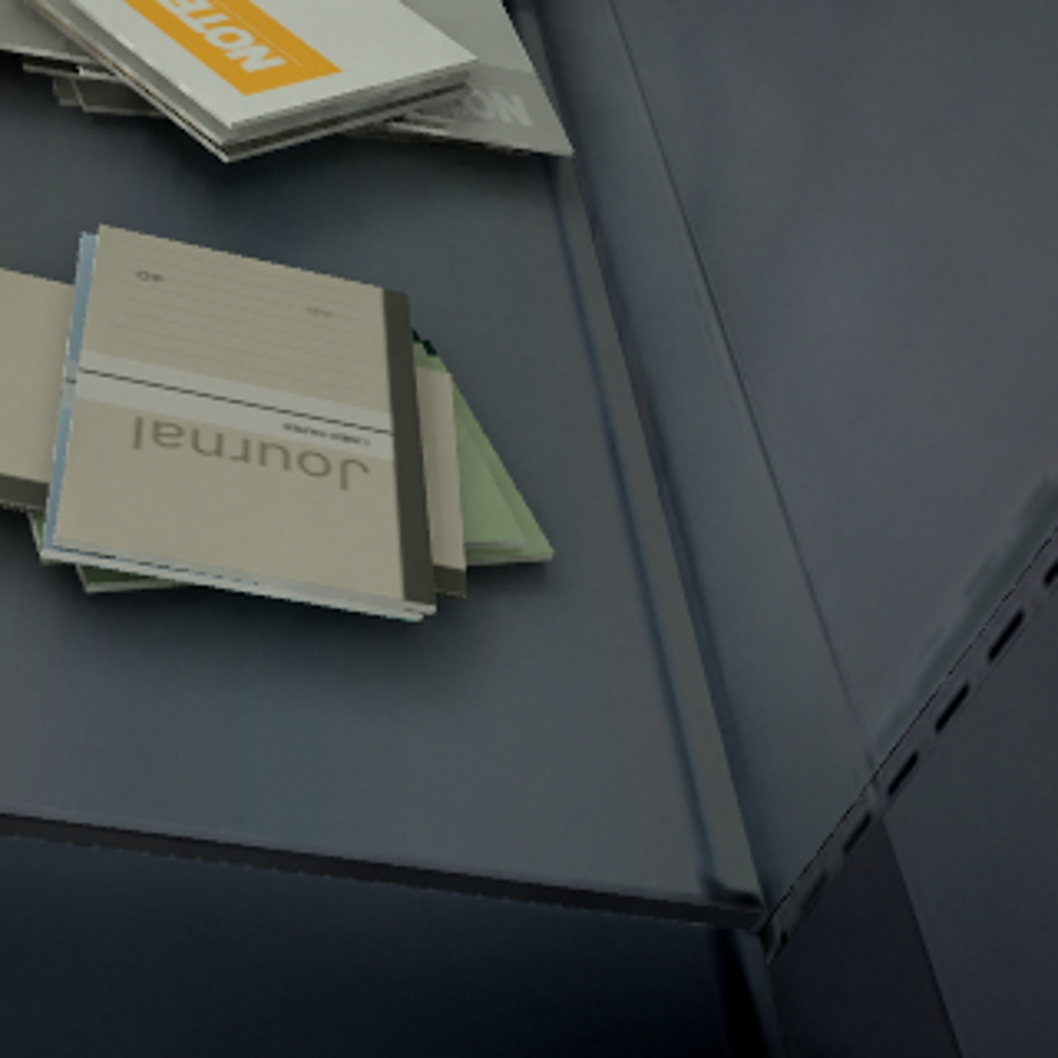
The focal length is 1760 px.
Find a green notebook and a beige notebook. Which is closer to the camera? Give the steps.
Green notebook: pixel (520, 514), depth ≈ 54.3 cm
Beige notebook: pixel (166, 441), depth ≈ 49.1 cm
Depths: 49.1 < 54.3
Answer: beige notebook
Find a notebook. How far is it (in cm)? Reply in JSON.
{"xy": [315, 130], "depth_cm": 63.9}
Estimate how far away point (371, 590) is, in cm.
47.2
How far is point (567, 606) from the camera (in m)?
0.54
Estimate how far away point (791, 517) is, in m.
0.51
